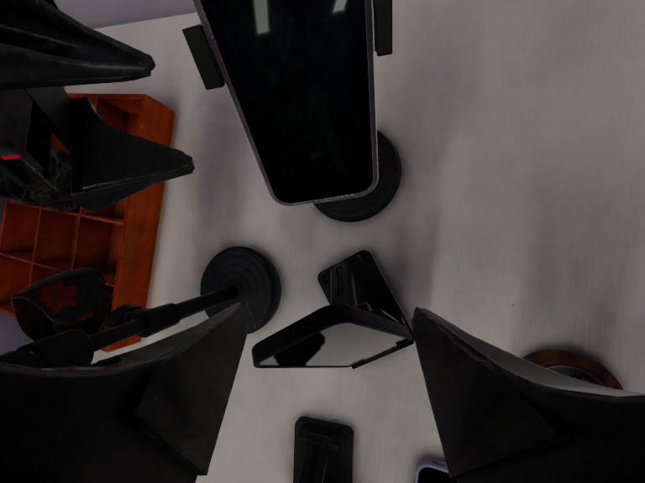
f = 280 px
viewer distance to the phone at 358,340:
8.3 inches
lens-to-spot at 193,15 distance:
16.5 inches
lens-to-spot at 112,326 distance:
9.2 inches
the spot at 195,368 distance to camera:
3.6 inches
